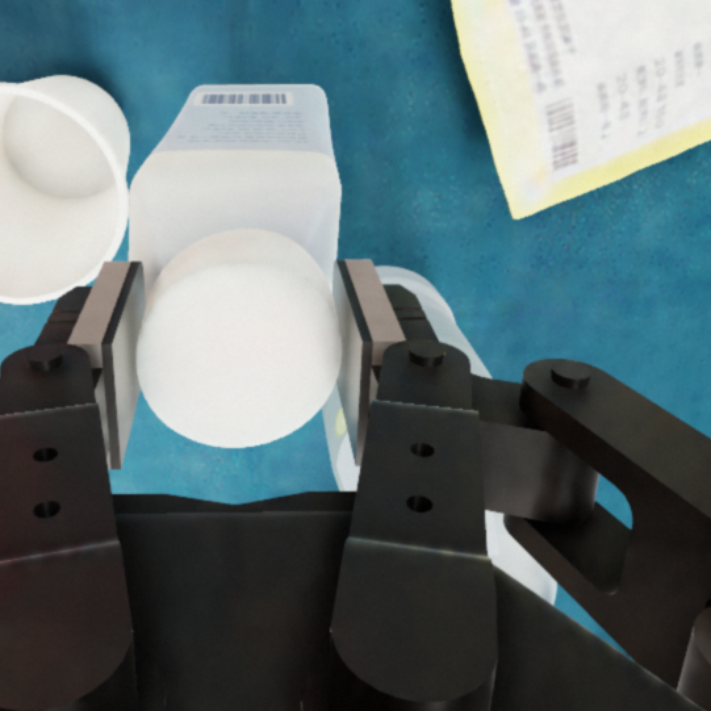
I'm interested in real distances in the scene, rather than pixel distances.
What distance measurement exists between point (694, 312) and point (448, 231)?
12.4 cm

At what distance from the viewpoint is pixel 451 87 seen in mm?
333

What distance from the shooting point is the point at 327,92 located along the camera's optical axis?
32.7cm

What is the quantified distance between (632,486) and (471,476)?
0.080ft

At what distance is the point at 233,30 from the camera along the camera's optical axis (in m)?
0.310

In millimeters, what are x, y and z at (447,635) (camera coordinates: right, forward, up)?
(6, 63, -20)

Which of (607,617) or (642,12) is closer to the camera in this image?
(607,617)

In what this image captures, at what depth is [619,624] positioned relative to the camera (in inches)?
4.16

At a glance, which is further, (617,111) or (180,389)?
(617,111)

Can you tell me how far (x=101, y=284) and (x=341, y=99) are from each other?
0.216m

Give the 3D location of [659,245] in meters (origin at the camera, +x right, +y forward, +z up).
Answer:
(0.134, 0.379, 0.050)

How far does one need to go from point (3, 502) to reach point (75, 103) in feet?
0.686

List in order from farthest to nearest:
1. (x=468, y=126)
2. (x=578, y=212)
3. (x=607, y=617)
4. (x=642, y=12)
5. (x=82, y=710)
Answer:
(x=578, y=212)
(x=468, y=126)
(x=642, y=12)
(x=607, y=617)
(x=82, y=710)

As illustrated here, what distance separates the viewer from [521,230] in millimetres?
367

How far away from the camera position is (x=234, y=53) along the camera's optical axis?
0.314 metres

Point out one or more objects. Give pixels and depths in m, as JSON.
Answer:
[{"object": "white cup", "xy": [26, 209], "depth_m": 0.307}]

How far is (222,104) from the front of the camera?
0.728 feet

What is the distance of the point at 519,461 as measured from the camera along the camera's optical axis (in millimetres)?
115
